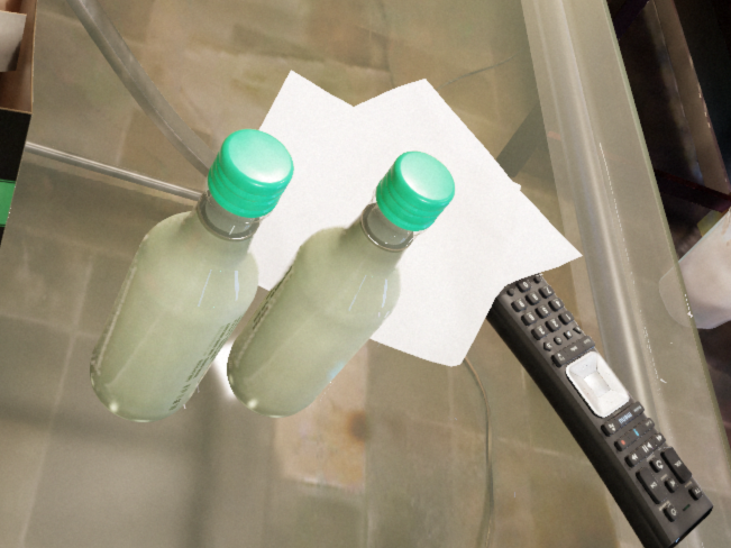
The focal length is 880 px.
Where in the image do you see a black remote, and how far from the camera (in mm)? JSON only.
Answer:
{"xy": [551, 347], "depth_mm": 502}

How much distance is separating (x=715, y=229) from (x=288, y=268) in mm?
1559

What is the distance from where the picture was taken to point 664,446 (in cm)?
50.1

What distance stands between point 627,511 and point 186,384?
259 mm

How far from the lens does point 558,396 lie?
0.495 m

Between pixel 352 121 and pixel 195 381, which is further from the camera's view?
pixel 352 121

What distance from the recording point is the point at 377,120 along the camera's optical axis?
1.903 ft

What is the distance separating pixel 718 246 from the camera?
1725 mm

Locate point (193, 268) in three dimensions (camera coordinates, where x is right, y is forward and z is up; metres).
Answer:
(-0.062, 0.315, 0.002)

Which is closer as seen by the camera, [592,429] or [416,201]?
[416,201]

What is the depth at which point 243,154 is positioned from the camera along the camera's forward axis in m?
0.284

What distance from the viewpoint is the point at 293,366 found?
1.263 feet

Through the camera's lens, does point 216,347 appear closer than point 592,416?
Yes

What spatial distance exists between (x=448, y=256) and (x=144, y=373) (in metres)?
0.215

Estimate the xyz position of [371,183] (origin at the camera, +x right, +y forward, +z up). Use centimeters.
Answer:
(0.3, 53.9, 5.6)

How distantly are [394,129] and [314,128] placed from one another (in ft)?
0.202

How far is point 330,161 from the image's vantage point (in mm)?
537

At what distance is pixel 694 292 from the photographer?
1.785 metres

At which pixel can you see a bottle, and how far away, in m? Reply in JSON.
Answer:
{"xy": [167, 322], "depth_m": 0.327}
